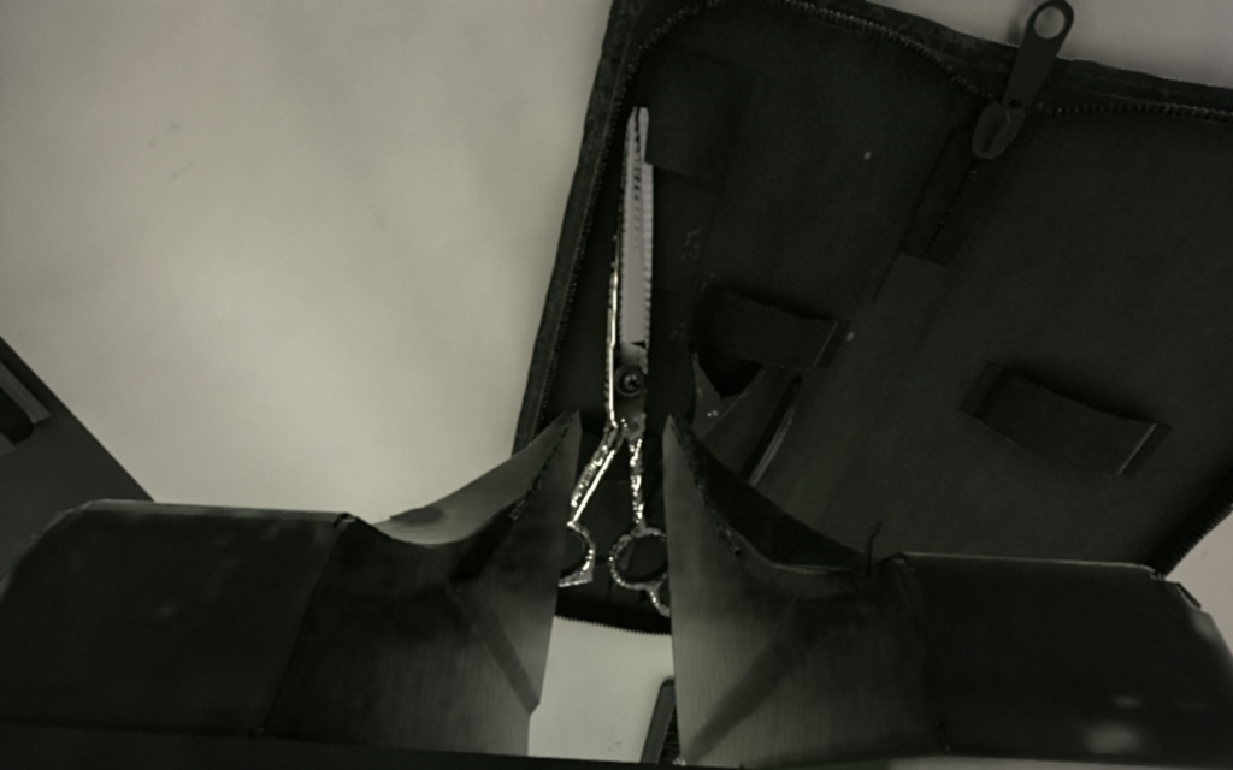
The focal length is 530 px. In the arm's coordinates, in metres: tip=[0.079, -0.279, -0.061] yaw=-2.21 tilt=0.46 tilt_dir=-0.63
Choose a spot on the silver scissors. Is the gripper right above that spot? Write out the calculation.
Silver scissors: at (623, 397)
Spot straight below the gripper: (623, 377)
Gap right in the picture ≈ 0.000 m
Gap up in the picture ≈ -0.007 m
Picture right, in the arm's axes = (cos(yaw), sin(yaw)) = (cos(-2.21), sin(-2.21)) = (-0.597, -0.803)
Picture up, in the arm's axes = (-sin(yaw), cos(yaw)) = (0.803, -0.597)
Move = gap right × picture right + gap up × picture up = 0.000 × (-0.597, -0.803) + (-0.007) × (0.803, -0.597) = (-0.006, 0.004) m
Target = tip + move = (0.079, -0.279) + (-0.006, 0.004) = (0.073, -0.275) m
Length of the move = √((-0.006)² + 0.004²) = 0.007 m
Lined up (within 0.02 m)? 0.007 < 0.02, so yes
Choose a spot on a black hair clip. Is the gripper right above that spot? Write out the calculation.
Black hair clip: at (713, 406)
Spot straight below the gripper: (623, 377)
Gap right in the picture ≈ 0.028 m
Gap up in the picture ≈ -0.011 m
Picture right, in the arm's axes = (cos(yaw), sin(yaw)) = (cos(-2.21), sin(-2.21)) = (-0.597, -0.803)
Picture up, in the arm's axes = (-sin(yaw), cos(yaw)) = (0.803, -0.597)
Move = gap right × picture right + gap up × picture up = 0.028 × (-0.597, -0.803) + (-0.011) × (0.803, -0.597) = (-0.026, -0.016) m
Target = tip + move = (0.079, -0.279) + (-0.026, -0.016) = (0.053, -0.295) m
Length of the move = √((-0.026)² + (-0.016)²) = 0.031 m
Lined up (within 0.02 m)? 0.031 ≥ 0.02, so no
